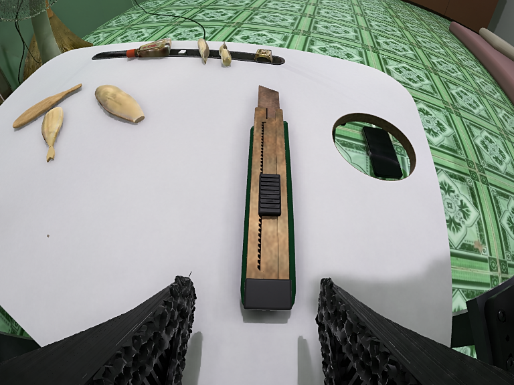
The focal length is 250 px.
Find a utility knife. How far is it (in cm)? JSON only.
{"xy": [265, 285], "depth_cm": 11.9}
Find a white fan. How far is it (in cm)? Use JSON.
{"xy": [43, 27], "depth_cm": 53.9}
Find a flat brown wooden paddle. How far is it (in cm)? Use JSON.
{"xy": [39, 106], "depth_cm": 21.4}
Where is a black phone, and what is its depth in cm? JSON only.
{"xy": [385, 164], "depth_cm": 50.0}
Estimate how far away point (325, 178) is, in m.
0.172
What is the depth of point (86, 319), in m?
0.112
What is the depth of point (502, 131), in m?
0.654
